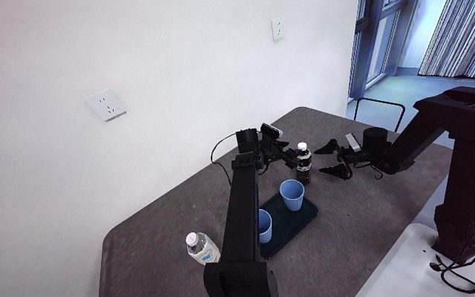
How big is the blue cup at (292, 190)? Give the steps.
Real size ≈ 11.7 cm
Edges: (292, 179), (292, 210)
Size in the image = 210 - 179 = 31 px
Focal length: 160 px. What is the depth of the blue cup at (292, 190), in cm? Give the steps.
Distance = focal length × real size / size in the image = 160 × 11.7 / 31 = 60.4 cm
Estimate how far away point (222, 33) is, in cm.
70.5
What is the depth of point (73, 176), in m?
0.63
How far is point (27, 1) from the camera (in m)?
0.42
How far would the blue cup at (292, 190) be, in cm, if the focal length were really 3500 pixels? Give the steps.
Distance = focal length × real size / size in the image = 3500 × 11.7 / 31 = 1321.0 cm
